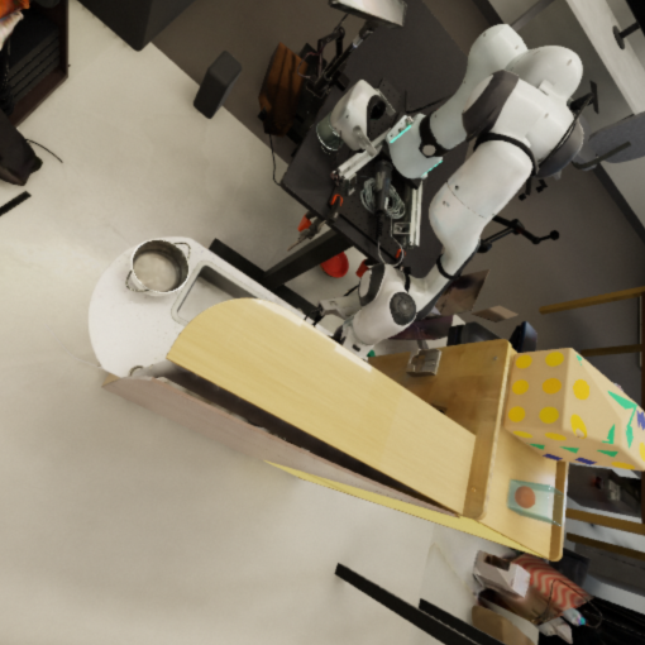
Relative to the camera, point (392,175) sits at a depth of 1.22 metres.
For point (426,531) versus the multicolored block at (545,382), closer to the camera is the multicolored block at (545,382).
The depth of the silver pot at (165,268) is 0.89 metres.
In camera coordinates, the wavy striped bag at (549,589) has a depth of 2.03 metres.
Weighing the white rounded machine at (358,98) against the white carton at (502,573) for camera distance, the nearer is the white rounded machine.
